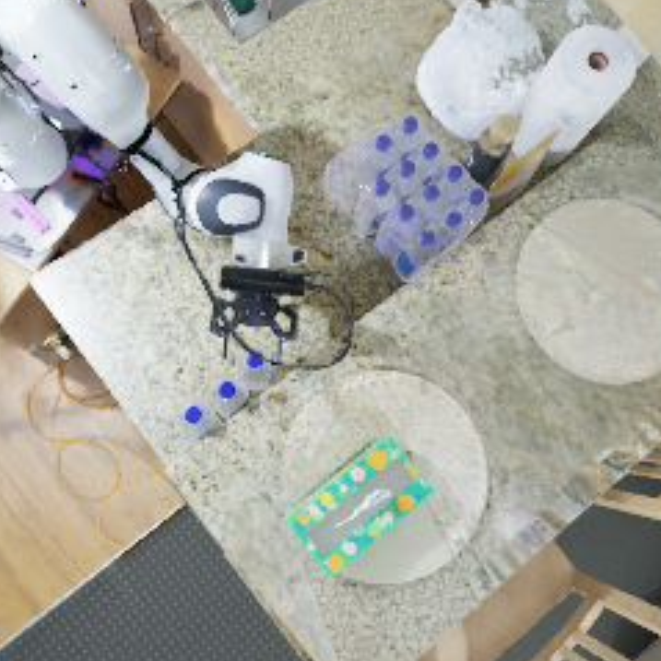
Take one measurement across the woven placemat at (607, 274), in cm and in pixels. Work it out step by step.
True span ≈ 37.2 cm
Endpoints: (607, 199), (607, 383)
Span in pixels = 383 − 199 = 184 px
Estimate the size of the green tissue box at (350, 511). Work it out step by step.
True span ≈ 22.4 cm
Endpoints: (307, 547), (412, 462)
Span in pixels = √((412 − 307)² + (547 − 462)²) = 135 px
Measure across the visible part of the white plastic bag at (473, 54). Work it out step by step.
True span ≈ 21.5 cm
Endpoints: (438, 36), (533, 85)
Span in pixels = √((533 − 438)² + (85 − 36)²) = 107 px
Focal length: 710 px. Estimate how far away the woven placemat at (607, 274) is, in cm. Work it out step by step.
Depth = focal length × true span / span in pixels = 710 × 37.2 / 184 = 143.5 cm
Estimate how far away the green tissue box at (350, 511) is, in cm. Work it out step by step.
Depth = focal length × true span / span in pixels = 710 × 22.4 / 135 = 117.8 cm
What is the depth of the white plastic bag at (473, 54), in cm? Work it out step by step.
Depth = focal length × true span / span in pixels = 710 × 21.5 / 107 = 142.7 cm
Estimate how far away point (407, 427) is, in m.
1.302
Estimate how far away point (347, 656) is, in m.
1.229
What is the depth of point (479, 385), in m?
1.336
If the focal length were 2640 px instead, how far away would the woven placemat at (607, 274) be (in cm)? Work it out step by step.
Depth = focal length × true span / span in pixels = 2640 × 37.2 / 184 = 533.7 cm
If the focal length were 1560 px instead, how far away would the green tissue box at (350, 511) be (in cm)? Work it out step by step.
Depth = focal length × true span / span in pixels = 1560 × 22.4 / 135 = 258.8 cm
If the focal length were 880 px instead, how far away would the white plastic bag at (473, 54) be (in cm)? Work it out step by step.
Depth = focal length × true span / span in pixels = 880 × 21.5 / 107 = 176.8 cm
